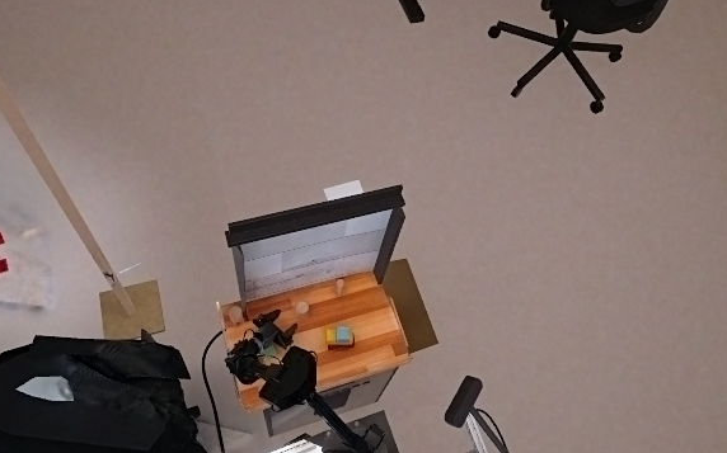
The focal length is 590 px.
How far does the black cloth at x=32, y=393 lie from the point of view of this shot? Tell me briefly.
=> Around 1.29 m.
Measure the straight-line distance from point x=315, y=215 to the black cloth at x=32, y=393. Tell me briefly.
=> ~0.74 m
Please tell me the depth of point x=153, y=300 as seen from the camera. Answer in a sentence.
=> It's 1.94 m away.
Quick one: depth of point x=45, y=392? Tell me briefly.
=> About 1.29 m.
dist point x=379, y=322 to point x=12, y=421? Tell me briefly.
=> Around 0.81 m.
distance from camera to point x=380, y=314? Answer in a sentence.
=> Its depth is about 1.46 m.
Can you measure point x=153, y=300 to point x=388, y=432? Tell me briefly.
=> Close to 1.00 m.
